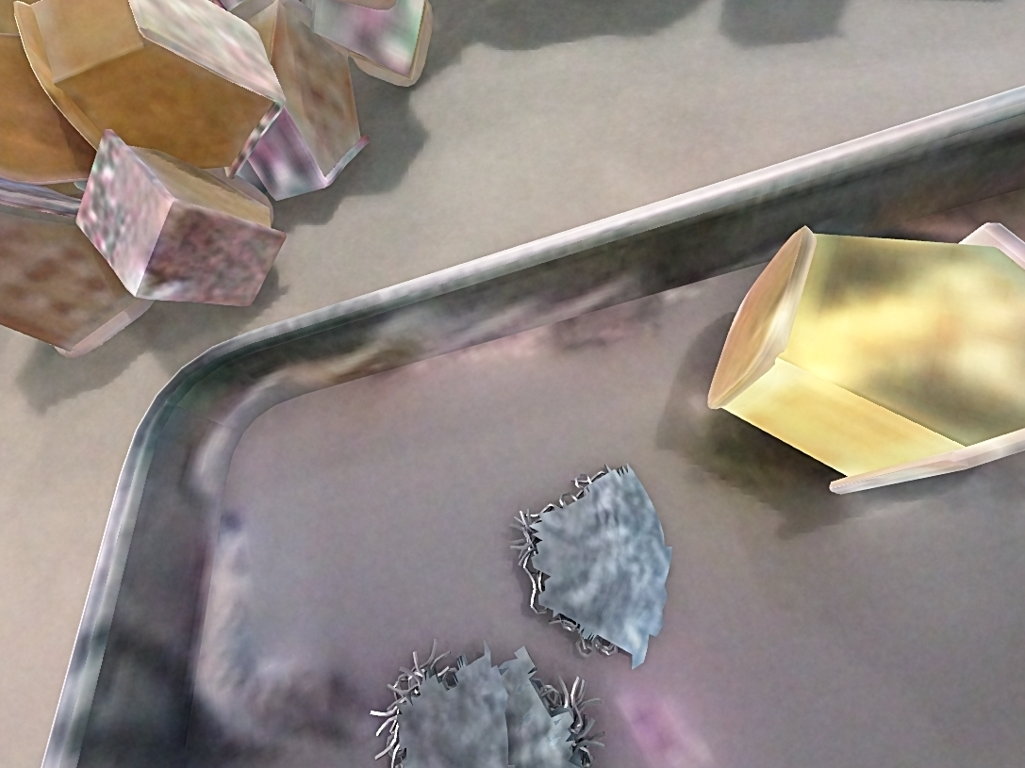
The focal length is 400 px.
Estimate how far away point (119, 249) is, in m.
0.157
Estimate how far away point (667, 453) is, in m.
0.139
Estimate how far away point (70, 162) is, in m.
0.168
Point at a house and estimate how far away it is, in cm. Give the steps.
Pixel: (890, 325)
Edge pixels: (888, 238), (892, 484)
Apparent size = √((892 - 888)² + (484 - 238)²) = 246 px
Physical size ≈ 6.6 cm
Distance = focal length · physical size / apparent size = 400 · 6.6 / 246 = 10.7 cm
